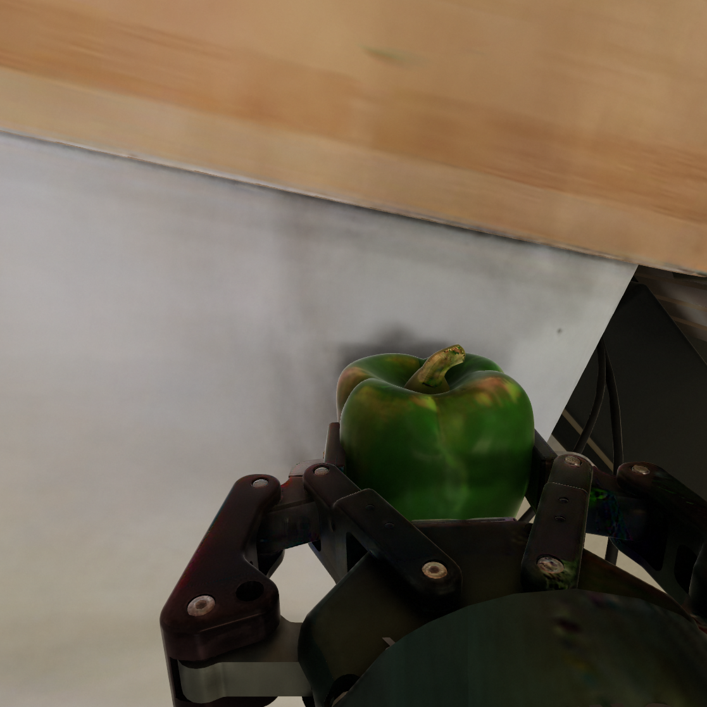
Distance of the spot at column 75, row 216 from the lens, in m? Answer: Depth: 0.215 m.
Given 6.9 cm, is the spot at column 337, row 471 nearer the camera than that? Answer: nope
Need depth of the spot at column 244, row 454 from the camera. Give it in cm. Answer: About 24.6 cm.
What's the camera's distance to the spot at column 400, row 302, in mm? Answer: Roughly 224 mm.
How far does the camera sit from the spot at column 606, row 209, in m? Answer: It's roughly 0.194 m from the lens.
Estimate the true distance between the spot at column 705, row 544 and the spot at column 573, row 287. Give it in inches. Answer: About 5.3 in.
